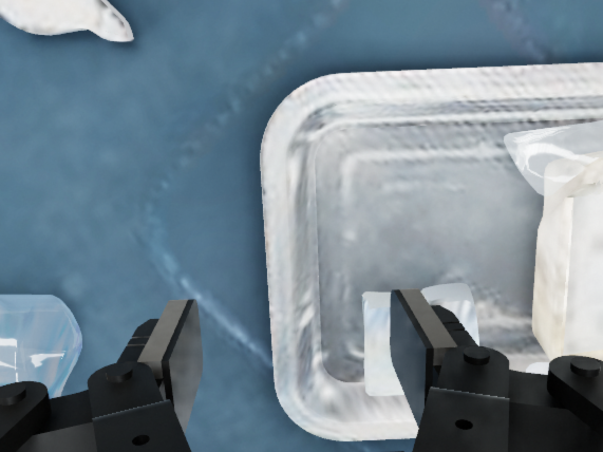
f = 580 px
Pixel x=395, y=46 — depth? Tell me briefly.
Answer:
About 0.265m from the camera.
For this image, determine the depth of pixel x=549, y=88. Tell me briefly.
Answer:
0.254m.
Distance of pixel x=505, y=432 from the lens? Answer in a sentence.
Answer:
It's 0.080m away.
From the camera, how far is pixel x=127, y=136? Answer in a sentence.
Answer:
I'd say 0.271m.
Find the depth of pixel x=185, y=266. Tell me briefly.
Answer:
Looks like 0.289m.
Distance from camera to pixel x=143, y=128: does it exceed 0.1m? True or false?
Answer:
True.
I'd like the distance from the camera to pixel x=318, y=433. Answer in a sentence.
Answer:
That's 0.297m.
